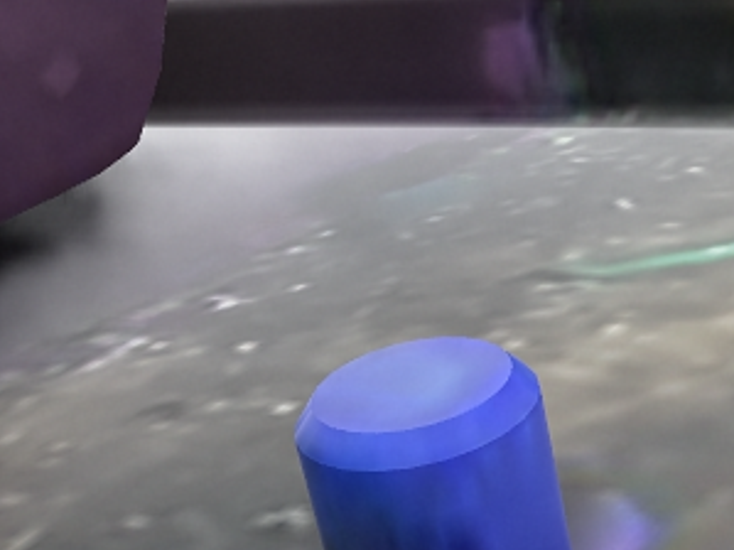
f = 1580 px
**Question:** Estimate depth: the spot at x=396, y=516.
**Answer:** 160 mm.

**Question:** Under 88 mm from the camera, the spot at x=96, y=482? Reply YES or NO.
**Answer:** NO.

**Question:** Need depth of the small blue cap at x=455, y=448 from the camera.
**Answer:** 158 mm.

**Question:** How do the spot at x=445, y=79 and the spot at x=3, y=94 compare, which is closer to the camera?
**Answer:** The spot at x=3, y=94.

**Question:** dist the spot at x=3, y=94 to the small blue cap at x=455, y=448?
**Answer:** 161 mm.

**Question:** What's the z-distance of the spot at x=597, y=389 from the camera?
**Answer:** 212 mm.

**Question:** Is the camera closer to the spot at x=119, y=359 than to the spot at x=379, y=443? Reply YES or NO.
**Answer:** NO.

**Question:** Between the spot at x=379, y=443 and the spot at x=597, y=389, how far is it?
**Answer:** 61 mm.

